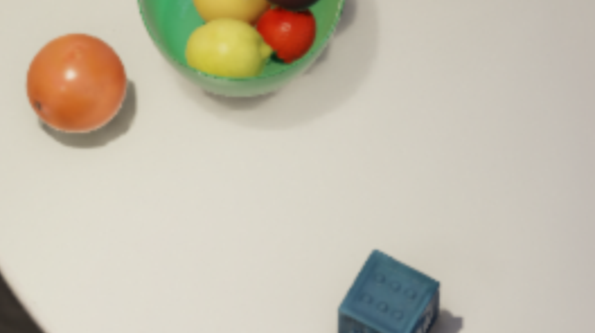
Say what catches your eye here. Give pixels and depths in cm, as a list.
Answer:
- blue cube (388,320): 395.7 cm

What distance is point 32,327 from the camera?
17.014 ft

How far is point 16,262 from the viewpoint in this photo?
4.033 meters

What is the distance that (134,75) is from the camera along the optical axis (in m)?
4.101

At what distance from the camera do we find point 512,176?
4066mm

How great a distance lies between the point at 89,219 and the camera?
404.8 cm

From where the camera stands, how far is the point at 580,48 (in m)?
4.113

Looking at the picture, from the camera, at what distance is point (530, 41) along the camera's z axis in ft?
13.501

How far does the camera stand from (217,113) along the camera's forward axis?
4087 mm
